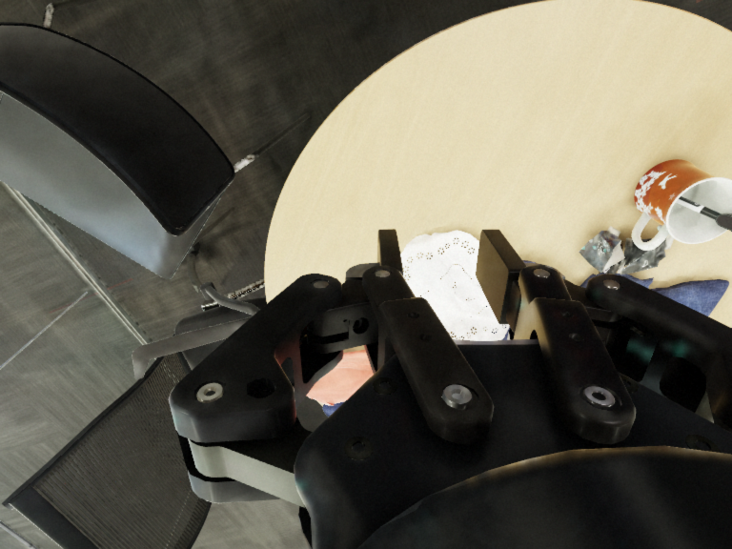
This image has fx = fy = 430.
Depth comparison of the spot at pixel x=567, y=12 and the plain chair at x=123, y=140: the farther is the plain chair at x=123, y=140.
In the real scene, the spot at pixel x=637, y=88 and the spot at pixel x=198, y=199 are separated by 68.7 cm, point to point.
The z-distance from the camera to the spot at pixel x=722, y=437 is 7.8 cm.
